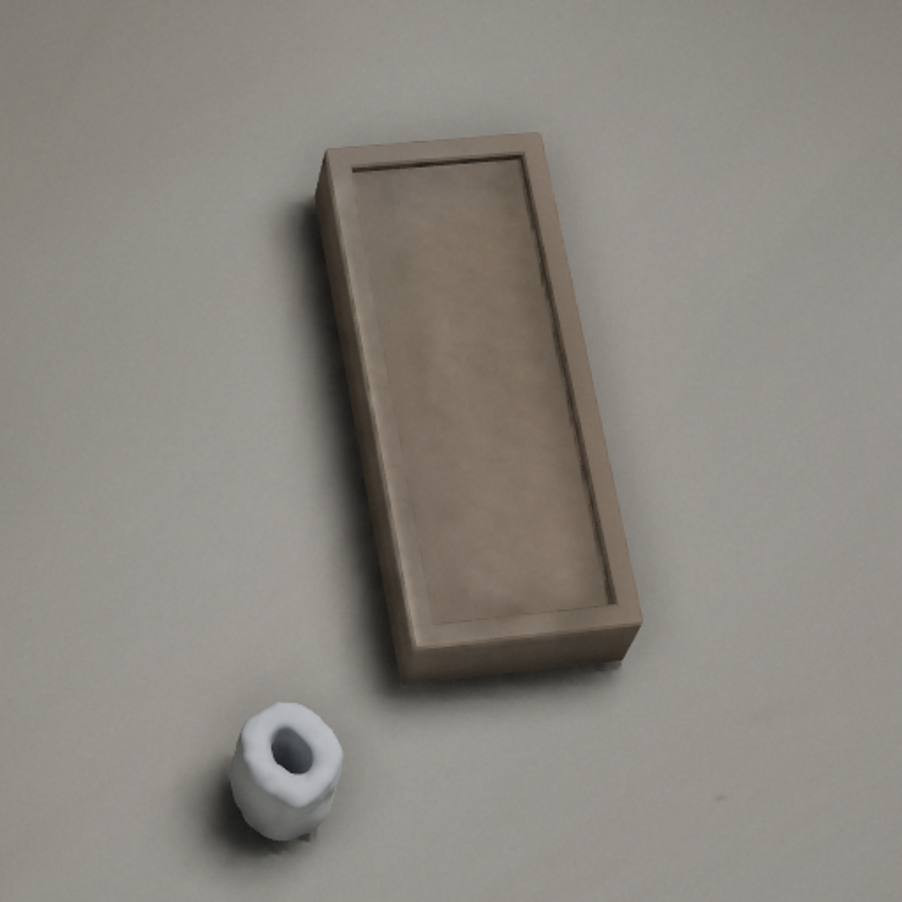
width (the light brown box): 4.9cm.
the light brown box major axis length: 11.4cm.
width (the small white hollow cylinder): 2.1cm.
